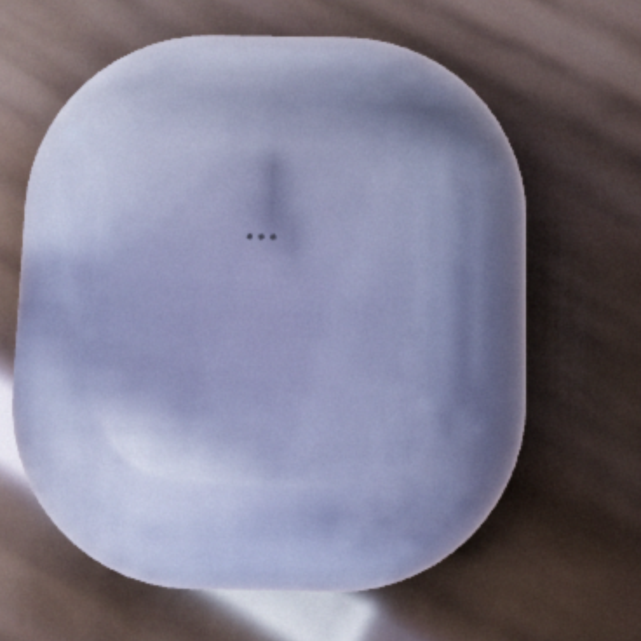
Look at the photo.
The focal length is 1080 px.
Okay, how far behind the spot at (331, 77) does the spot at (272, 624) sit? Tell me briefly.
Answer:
by 2.2 cm
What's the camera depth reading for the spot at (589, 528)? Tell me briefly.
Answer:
11.3 cm or so.
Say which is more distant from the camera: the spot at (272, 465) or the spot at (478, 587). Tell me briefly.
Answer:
The farther one is the spot at (478, 587).
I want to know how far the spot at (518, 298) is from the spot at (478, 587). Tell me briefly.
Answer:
Somewhere around 3.5 cm.
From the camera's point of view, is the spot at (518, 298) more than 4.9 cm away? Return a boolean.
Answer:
True
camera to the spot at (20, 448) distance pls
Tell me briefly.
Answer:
I'd say 9.8 cm.
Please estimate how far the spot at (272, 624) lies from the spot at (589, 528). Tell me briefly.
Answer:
I get 3.4 cm.
